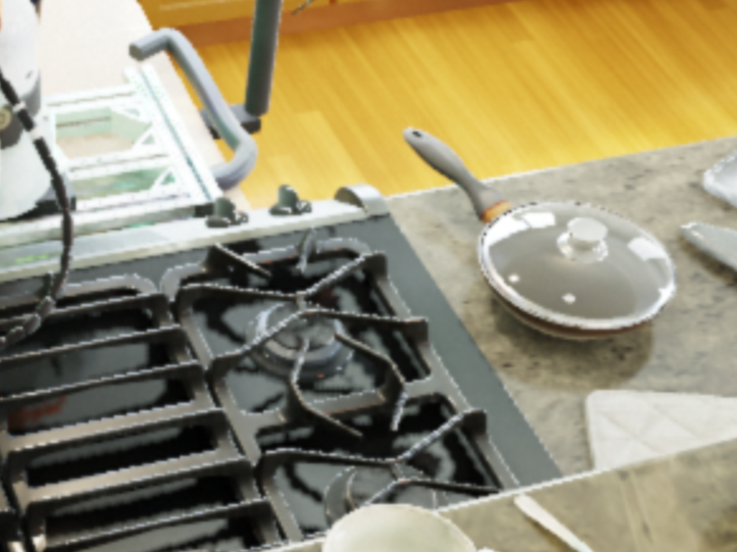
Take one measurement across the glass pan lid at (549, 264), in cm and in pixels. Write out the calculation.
Actual size: about 19.1 cm
Edge pixels: (483, 264), (670, 264)
Apparent size = 670 - 483 = 187 px
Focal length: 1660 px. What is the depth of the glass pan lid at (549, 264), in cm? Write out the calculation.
Distance = focal length * actual size / apparent size = 1660 * 19.1 / 187 = 169.6 cm
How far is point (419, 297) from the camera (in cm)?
169.5
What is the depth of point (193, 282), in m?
1.663
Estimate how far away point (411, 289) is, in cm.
170.2
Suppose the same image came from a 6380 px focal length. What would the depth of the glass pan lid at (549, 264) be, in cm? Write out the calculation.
Distance = focal length * actual size / apparent size = 6380 * 19.1 / 187 = 651.6 cm
